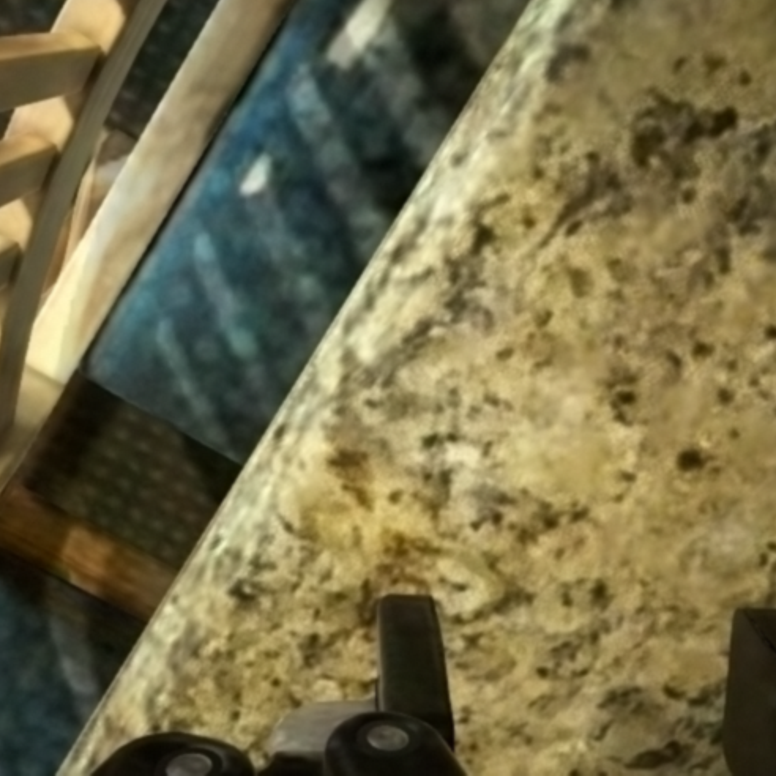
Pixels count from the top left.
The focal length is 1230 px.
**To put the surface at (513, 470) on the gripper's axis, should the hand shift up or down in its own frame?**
Down.

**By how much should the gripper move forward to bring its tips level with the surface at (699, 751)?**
~142 mm.

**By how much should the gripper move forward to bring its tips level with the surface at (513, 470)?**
~130 mm.

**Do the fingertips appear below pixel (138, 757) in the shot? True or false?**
False.

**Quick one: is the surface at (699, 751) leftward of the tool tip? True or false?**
False.

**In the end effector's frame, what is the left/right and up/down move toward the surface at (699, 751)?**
59 mm to the right, then 91 mm down.

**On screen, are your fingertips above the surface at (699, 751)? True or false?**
True.

